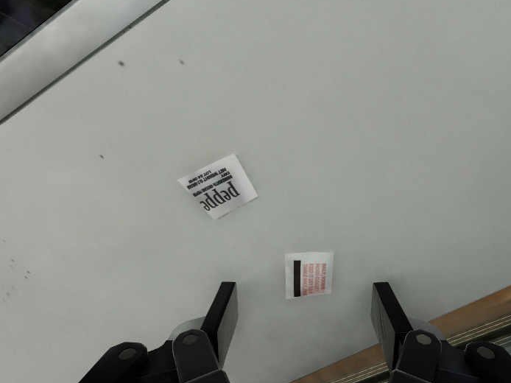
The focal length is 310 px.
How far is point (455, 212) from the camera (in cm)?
15.7
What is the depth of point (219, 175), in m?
0.143
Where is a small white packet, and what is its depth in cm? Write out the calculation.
Position in the image: (232, 192)
Edges: (195, 200), (245, 173)
Span in the image = sqrt((245 - 195)**2 + (200 - 173)**2) = 57 px
Physical span ~ 2.8 cm
Depth = focal length * physical span / span in the image = 310 * 2.8 / 57 = 15.2 cm
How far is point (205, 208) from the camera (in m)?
0.151
